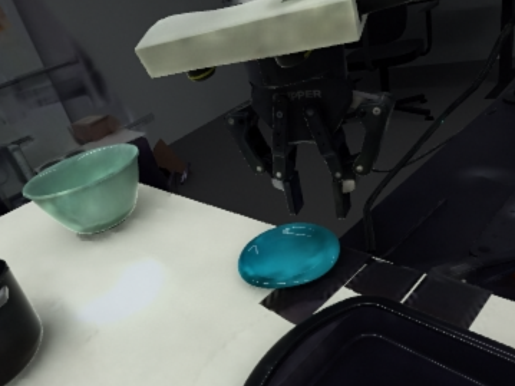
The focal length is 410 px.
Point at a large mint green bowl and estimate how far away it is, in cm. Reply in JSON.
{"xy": [112, 190], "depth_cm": 53.8}
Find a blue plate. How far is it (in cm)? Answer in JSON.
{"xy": [268, 250], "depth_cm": 43.6}
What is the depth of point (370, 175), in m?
2.170
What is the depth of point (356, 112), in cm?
29.1
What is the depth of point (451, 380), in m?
0.259
